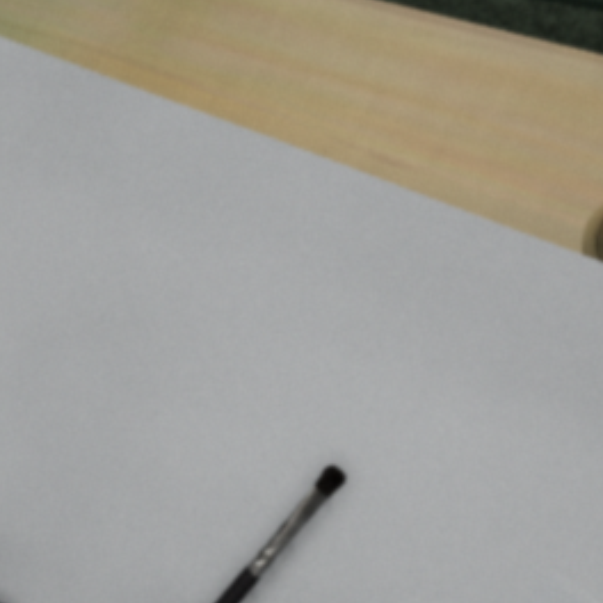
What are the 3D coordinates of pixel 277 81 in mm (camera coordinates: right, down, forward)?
(-13, -119, 326)

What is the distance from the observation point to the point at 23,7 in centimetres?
38.5

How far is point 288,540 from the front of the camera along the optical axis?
0.24 metres

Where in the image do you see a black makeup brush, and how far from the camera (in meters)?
[240,583], 0.235 meters

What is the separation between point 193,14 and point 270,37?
0.05 m

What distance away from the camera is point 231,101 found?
1.079 feet

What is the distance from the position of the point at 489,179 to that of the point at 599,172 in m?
0.05

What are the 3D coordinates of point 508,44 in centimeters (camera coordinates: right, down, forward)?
(10.1, -12.7, 30.2)

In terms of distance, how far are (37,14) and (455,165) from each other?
0.923 feet

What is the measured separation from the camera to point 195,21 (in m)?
0.35

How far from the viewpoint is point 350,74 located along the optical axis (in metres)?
0.32

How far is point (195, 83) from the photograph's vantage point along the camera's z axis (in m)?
0.34

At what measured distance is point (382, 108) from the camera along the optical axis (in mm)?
308

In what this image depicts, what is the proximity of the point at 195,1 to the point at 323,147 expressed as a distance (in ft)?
0.43

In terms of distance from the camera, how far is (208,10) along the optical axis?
0.35 metres
